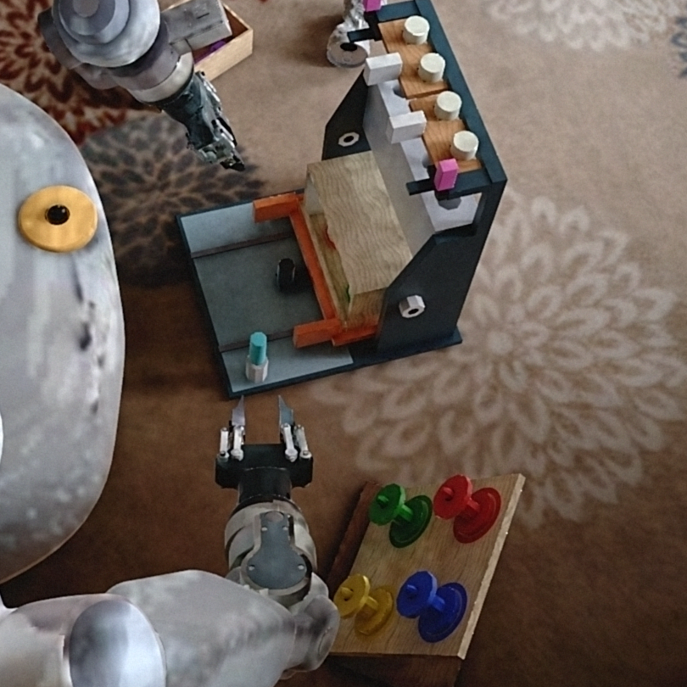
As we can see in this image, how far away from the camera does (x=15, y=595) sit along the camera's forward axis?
134.2cm

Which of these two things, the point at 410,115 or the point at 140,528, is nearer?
the point at 410,115

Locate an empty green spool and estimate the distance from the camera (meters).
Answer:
[406,519], 1.328 meters

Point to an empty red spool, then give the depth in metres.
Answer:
(474, 518), 1.253 metres

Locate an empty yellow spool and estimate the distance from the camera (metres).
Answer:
[371,612], 1.282 metres

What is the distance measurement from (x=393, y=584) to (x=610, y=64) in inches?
32.05

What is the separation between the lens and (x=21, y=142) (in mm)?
1284

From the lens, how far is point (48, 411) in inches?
45.70

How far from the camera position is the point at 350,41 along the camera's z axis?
130.5 centimetres

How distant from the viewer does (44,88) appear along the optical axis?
1.634 m

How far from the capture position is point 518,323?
1.540 m

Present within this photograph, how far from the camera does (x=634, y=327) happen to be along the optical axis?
61.09 inches

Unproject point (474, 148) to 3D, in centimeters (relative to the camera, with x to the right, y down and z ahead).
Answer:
(12.4, -18.5, 122.6)

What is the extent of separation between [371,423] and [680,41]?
0.725 meters

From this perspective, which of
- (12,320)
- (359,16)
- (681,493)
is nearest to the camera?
(12,320)

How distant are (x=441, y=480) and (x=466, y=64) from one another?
1.932 feet

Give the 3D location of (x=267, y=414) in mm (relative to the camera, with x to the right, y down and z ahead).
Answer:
(-85, 80, 1459)

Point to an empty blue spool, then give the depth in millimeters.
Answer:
(444, 608), 1207 millimeters

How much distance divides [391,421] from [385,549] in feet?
0.575

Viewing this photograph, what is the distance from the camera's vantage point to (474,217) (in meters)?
1.296

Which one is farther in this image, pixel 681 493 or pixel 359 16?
pixel 359 16
